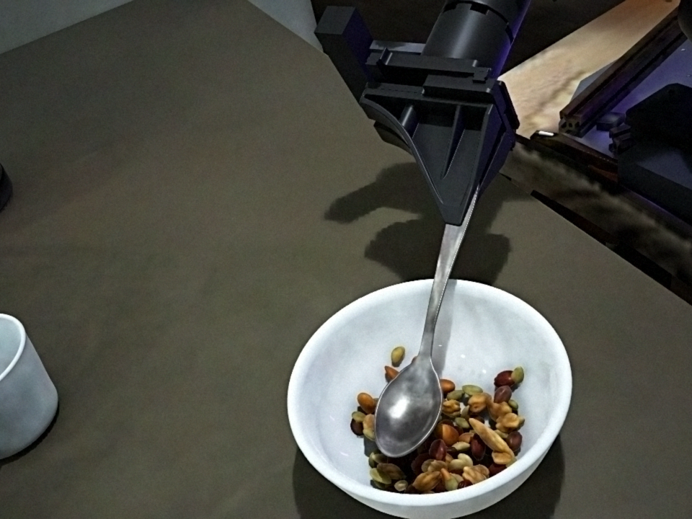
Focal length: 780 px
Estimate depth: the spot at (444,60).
514 mm

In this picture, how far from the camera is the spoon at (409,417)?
461 mm

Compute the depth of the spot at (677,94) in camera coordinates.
714 mm

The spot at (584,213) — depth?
726 mm

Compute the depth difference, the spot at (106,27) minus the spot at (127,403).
587 mm

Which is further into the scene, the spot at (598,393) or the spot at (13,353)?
The spot at (13,353)

